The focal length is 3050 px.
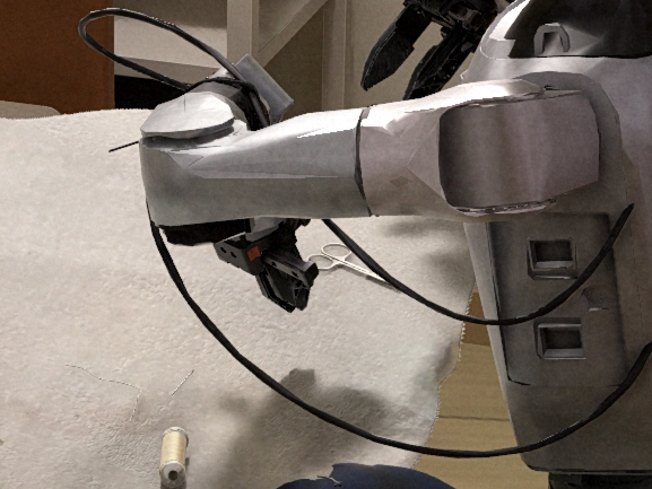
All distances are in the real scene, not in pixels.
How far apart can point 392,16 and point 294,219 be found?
6.154 feet

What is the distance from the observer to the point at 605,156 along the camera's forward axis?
5.932ft

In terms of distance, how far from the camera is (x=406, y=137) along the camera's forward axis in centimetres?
176.1

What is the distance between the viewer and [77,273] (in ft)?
7.384

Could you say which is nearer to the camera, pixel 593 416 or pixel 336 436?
pixel 593 416

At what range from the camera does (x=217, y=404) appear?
2.114 m

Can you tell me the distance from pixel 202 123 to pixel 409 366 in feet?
1.218

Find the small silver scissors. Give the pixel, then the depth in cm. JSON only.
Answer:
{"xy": [365, 272], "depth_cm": 224.0}

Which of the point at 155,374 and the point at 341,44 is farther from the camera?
the point at 341,44

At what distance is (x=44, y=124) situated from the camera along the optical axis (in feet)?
7.918

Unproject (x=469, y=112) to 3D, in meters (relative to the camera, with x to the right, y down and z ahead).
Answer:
(0.082, -0.076, 1.753)

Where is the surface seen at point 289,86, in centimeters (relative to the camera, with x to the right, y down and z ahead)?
(-4.7, -20.8, 400.2)

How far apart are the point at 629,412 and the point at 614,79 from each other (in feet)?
0.721

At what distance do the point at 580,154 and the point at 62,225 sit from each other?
0.627m

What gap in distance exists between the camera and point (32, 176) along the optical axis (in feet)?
7.715

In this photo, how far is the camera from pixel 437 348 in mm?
2156

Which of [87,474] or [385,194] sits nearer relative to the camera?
[385,194]

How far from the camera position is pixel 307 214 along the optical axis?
5.884 ft

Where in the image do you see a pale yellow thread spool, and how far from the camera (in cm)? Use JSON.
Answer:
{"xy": [171, 443], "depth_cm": 203.9}
